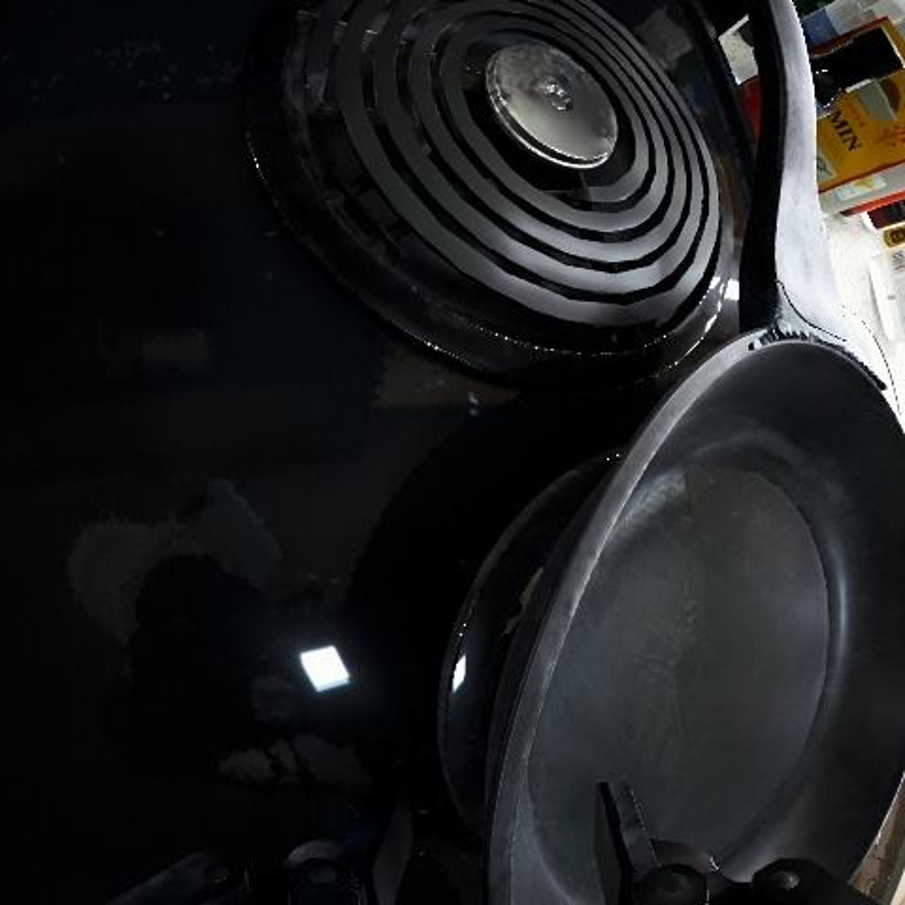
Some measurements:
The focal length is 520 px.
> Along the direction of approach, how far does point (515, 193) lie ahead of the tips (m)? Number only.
0.029
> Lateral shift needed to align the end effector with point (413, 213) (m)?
left: 0.026
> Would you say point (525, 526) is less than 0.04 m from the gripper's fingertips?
no
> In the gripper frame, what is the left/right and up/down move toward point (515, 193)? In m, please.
right: 0.003; up: 0.177
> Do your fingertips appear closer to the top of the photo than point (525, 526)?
no
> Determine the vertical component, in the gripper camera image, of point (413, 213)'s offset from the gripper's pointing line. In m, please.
up: 0.159
